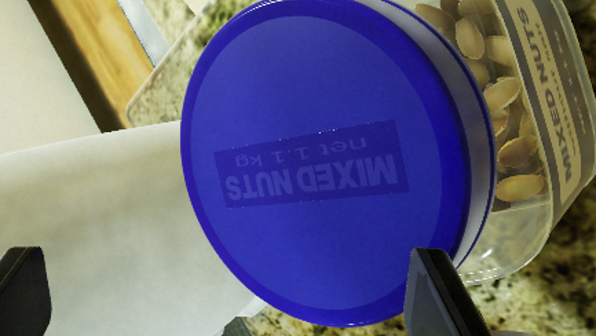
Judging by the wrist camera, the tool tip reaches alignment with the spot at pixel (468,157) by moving up.
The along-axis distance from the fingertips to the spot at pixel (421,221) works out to 15 millimeters.
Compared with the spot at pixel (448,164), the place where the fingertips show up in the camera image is lower.
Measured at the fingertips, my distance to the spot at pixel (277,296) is 63 millimeters.
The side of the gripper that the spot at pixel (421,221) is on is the right.
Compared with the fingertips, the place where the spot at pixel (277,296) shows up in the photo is lower.
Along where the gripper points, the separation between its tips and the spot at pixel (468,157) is 13 millimeters.
